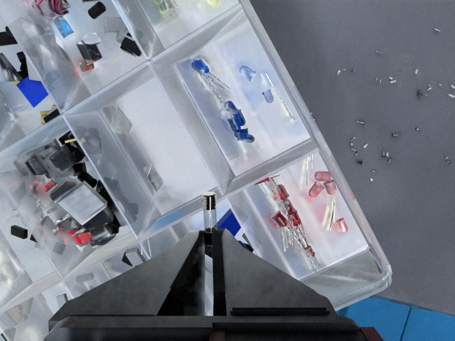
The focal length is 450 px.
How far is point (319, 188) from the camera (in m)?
0.22
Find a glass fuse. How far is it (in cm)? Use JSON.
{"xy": [211, 218], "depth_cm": 15.9}
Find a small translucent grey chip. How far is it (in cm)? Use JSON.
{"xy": [156, 177], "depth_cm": 23.2}
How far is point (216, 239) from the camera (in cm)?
14.7
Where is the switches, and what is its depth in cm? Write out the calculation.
Pixel: (99, 205)
Opposite edges: (41, 143), (102, 245)
Apparent size = sqrt((102 - 41)^2 + (245 - 143)^2) = 119 px
Real size: about 5.8 cm
Depth = focal length * real size / apparent size = 450 * 5.8 / 119 = 21.9 cm
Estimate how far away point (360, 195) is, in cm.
30.0
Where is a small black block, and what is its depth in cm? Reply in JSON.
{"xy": [14, 230], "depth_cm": 24.9}
